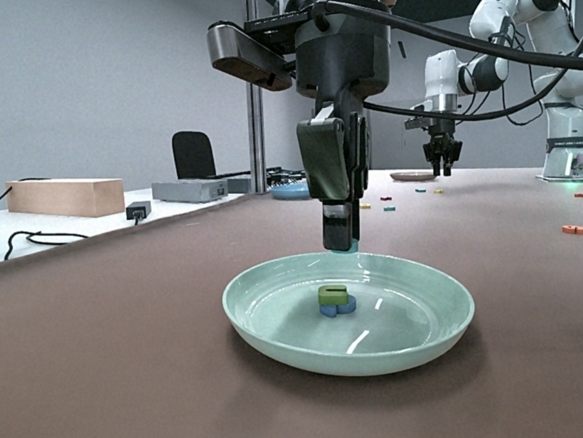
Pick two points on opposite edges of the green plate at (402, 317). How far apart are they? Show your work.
True size: about 18.6 cm
Edges: (224, 311), (472, 317)
Apparent size = sqrt((472 - 224)^2 + (317 - 311)^2) = 248 px
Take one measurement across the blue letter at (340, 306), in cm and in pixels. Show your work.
True size: about 3.2 cm
Edges: (320, 313), (356, 301)
Apparent size = sqrt((356 - 320)^2 + (313 - 301)^2) = 38 px
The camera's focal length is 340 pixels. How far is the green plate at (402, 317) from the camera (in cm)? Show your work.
Depth = focal length * true size / apparent size = 340 * 18.6 / 248 = 25.5 cm
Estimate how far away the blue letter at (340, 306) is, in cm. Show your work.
Depth = focal length * true size / apparent size = 340 * 3.2 / 38 = 28.6 cm
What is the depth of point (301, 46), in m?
0.257
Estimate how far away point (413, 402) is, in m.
0.194
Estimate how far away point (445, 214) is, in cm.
71.7
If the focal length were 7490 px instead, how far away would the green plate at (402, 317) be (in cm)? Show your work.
Depth = focal length * true size / apparent size = 7490 * 18.6 / 248 = 561.8 cm
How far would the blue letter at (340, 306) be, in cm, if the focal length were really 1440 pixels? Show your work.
Depth = focal length * true size / apparent size = 1440 * 3.2 / 38 = 121.3 cm
